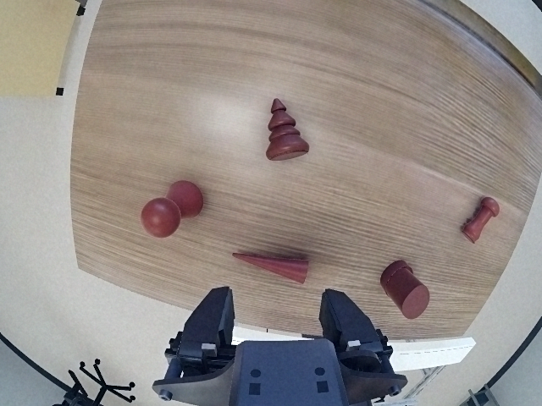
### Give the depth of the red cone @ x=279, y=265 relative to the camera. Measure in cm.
Estimated at 22.7 cm.

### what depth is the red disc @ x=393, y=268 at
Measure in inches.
9.2 in.

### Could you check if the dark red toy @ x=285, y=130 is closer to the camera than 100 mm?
no

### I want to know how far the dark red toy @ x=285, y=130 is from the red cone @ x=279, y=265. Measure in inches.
My estimate is 4.9 in.

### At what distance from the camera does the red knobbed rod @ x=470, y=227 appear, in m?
Its depth is about 0.212 m.

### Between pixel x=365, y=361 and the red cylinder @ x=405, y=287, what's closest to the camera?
Pixel x=365, y=361, by the look of it.

